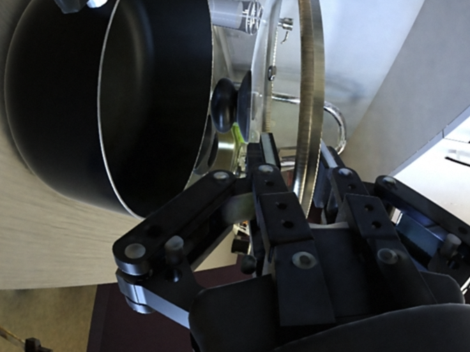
Q1. would 30 centimeters of forward travel leave the gripper short of the black cooking pot at 111,51
Reply YES or NO.
A1. NO

Q2. For the black cooking pot at 111,51, what's the left/right correction for the gripper in cm? Use a full sentence.
A2. Relative to the jaws, the side-to-side position of the black cooking pot at 111,51 is 16.8 centimeters to the left.

